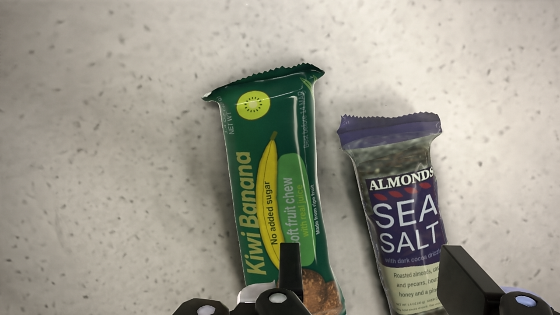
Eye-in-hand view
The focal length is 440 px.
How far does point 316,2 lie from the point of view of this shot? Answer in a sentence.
Measured from the camera, point 316,2 is 20.3 centimetres away.
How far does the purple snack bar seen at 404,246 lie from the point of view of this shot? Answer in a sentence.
Measured from the camera, the purple snack bar seen at 404,246 is 20.3 centimetres away.
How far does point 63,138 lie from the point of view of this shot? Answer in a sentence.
Measured from the camera, point 63,138 is 22.4 centimetres away.
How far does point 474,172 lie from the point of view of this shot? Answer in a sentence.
Measured from the camera, point 474,172 is 21.4 centimetres away.
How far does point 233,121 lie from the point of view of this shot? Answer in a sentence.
Measured from the camera, point 233,121 is 19.2 centimetres away.
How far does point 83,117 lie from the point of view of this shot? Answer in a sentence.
Measured from the camera, point 83,117 is 22.1 centimetres away.
